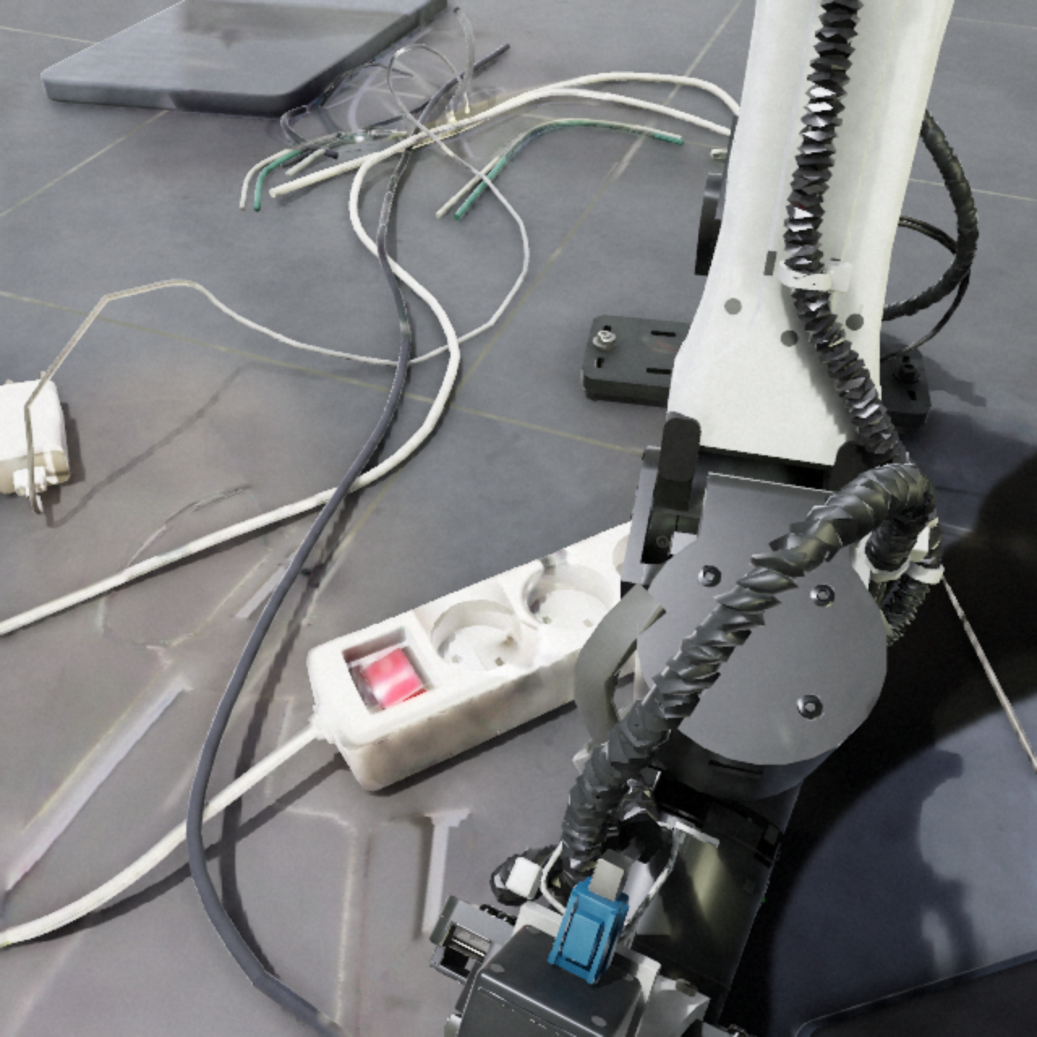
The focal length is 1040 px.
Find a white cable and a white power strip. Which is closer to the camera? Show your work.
White cable: pixel (674, 78), depth ~ 96.2 cm
White power strip: pixel (422, 716), depth ~ 41.0 cm
Depths: 41.0 < 96.2
Answer: white power strip
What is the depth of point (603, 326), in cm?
64.6
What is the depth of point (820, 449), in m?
0.309
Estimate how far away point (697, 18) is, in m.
1.097
